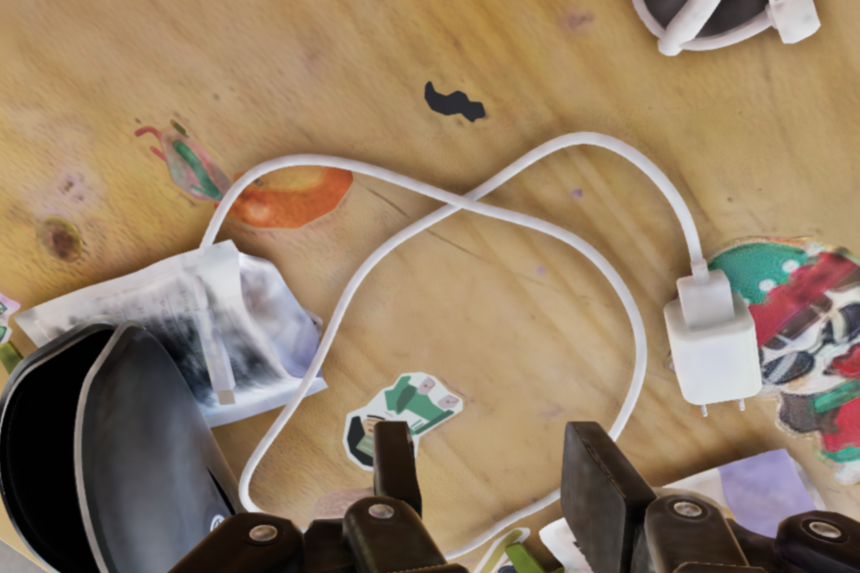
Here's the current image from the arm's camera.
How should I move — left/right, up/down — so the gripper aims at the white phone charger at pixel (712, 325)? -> 9.4 centimetres to the right, 0.4 centimetres up
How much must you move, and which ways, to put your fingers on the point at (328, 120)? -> 3.5 centimetres to the left, 7.1 centimetres up, 11.3 centimetres forward
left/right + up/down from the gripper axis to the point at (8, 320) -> 17.4 centimetres to the left, 1.3 centimetres down
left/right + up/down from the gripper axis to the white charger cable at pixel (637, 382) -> 7.4 centimetres to the right, 2.0 centimetres down
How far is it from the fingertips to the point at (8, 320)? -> 24.0 centimetres
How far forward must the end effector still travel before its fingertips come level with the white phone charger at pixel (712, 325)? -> 9.3 centimetres
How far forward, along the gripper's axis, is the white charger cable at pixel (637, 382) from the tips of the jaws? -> 10.4 centimetres
